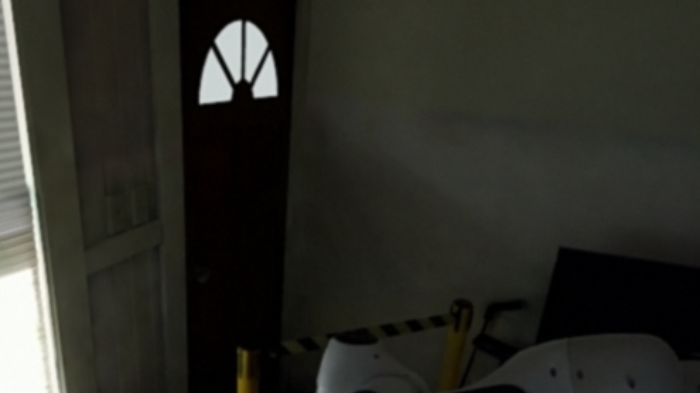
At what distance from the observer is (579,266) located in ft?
6.889

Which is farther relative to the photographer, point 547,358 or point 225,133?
point 225,133

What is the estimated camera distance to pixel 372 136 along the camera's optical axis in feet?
8.443

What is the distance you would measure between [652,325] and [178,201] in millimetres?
1753

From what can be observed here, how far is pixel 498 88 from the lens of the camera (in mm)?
2357

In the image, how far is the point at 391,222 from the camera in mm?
2625

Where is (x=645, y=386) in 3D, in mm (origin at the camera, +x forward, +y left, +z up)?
(617, -330, -214)

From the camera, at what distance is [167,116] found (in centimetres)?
169.4

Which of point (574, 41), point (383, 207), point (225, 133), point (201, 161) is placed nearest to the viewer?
point (201, 161)

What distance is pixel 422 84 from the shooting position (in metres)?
2.456

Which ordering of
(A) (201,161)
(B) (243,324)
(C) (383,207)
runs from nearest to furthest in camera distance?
(A) (201,161), (B) (243,324), (C) (383,207)

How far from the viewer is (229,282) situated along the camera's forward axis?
2.277 metres

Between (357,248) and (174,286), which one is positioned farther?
(357,248)

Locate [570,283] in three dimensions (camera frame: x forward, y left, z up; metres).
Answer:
(2.122, -0.831, -0.333)

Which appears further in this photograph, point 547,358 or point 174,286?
point 174,286

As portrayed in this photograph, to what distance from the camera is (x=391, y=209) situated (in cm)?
261.3

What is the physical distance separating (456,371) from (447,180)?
88.0 cm

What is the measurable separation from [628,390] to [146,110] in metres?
1.430

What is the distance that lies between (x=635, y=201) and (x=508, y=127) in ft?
1.879

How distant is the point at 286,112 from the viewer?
2532mm

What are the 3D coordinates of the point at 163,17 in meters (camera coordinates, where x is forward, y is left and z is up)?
(1.627, 0.526, 0.494)

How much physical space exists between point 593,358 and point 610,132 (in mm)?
1805

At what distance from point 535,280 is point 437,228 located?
1.578ft
